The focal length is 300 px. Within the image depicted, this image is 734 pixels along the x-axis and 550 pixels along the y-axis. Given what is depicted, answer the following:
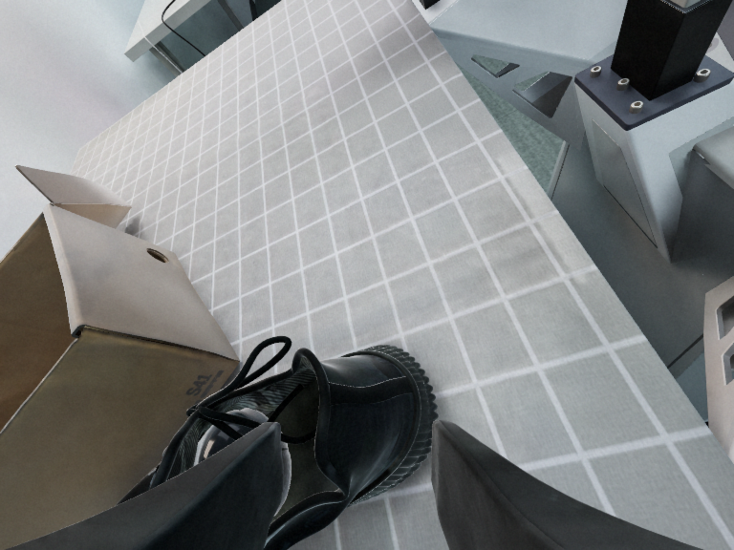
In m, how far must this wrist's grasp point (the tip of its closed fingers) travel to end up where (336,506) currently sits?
0.091

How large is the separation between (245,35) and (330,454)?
2.475ft

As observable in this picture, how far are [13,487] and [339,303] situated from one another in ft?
0.777

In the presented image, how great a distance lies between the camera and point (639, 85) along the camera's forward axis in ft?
0.716

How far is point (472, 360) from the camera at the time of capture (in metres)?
0.202

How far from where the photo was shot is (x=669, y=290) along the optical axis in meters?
0.396

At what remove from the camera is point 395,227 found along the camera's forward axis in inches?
10.60

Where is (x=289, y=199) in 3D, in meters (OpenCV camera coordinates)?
(-0.089, -0.087, 0.345)

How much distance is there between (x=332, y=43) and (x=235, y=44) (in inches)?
11.22

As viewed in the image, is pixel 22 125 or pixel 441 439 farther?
pixel 22 125

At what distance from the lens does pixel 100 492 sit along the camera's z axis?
24.0 cm

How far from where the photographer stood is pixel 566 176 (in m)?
0.539

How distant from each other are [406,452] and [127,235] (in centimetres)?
37.0

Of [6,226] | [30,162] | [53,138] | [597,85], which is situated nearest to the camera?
[597,85]

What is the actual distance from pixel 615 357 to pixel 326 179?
0.289 m

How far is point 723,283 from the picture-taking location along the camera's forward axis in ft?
0.996

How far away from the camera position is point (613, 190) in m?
0.393

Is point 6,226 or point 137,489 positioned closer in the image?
point 137,489

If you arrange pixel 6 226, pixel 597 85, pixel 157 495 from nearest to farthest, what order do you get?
pixel 157 495 → pixel 597 85 → pixel 6 226

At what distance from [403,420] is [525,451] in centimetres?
7.3

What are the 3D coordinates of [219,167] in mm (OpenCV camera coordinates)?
(-213, -155, 437)

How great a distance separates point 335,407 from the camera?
0.129 meters

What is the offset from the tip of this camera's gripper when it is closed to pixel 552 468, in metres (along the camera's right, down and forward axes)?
(0.104, 0.050, 0.072)

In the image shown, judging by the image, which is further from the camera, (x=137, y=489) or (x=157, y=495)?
(x=137, y=489)

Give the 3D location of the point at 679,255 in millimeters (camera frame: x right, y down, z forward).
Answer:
(359, -23, 348)

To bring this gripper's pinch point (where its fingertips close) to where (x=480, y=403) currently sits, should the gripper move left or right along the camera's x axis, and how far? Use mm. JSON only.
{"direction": "right", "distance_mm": 74}

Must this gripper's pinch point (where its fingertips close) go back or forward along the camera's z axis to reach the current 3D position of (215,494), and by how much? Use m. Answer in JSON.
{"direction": "back", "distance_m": 0.039}
